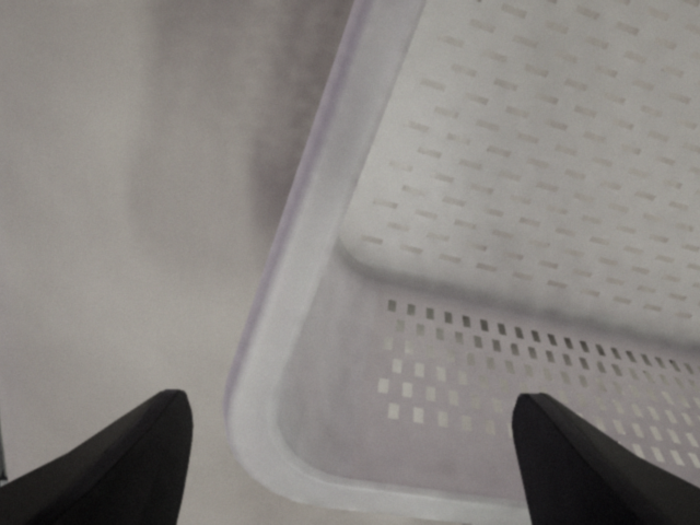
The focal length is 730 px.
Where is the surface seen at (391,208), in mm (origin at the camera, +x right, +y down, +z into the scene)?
(18, -23, 314)

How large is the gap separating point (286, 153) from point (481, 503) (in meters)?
0.15

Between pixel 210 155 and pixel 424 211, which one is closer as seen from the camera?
pixel 210 155

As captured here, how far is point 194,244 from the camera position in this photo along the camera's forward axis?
1.015 ft

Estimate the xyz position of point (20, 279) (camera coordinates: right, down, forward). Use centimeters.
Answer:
(-13.5, 0.7, 30.5)

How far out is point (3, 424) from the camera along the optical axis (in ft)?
1.12

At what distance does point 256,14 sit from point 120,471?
0.20 meters

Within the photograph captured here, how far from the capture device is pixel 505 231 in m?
0.33

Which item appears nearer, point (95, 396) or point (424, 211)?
point (424, 211)

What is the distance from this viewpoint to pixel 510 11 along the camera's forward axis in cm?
28.0

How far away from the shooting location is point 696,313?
0.37 metres

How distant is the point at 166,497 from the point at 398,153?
0.653ft

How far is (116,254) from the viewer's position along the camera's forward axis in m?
0.31

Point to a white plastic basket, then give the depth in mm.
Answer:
(302, 406), 249 mm

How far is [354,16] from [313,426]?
5.47 inches

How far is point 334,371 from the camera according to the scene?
10.82 inches

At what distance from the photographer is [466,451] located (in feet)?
0.90

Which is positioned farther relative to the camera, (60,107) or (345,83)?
(60,107)
